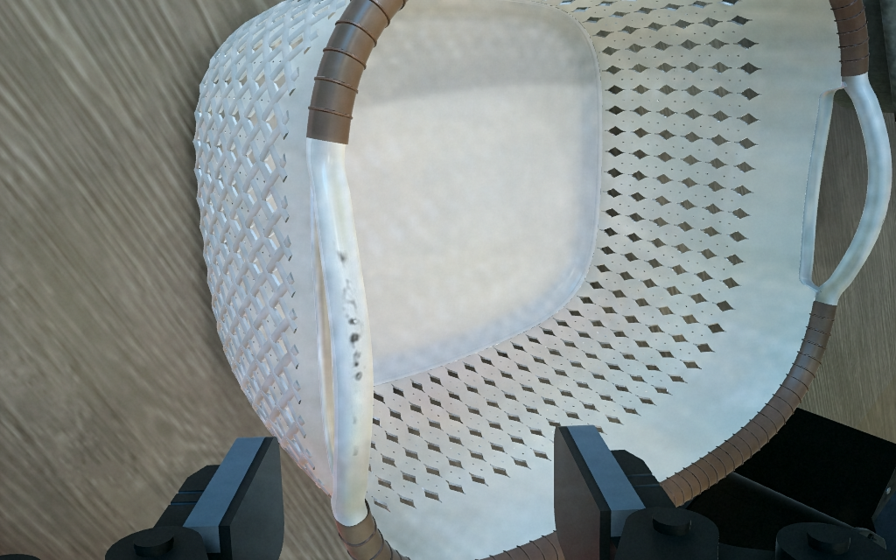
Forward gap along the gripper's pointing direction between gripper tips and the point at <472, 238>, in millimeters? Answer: About 306 millimeters
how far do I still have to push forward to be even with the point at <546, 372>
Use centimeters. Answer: About 29.0 centimeters
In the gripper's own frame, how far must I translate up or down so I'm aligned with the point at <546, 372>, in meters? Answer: Down by 0.067 meters
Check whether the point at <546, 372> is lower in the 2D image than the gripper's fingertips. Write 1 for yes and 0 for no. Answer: 0
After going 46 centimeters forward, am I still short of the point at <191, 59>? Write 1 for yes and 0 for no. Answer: 0
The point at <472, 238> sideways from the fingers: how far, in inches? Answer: Right by 1.1 inches
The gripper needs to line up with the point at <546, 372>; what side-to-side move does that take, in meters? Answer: Right by 0.069 meters
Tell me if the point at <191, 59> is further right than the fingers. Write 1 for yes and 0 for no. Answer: 0
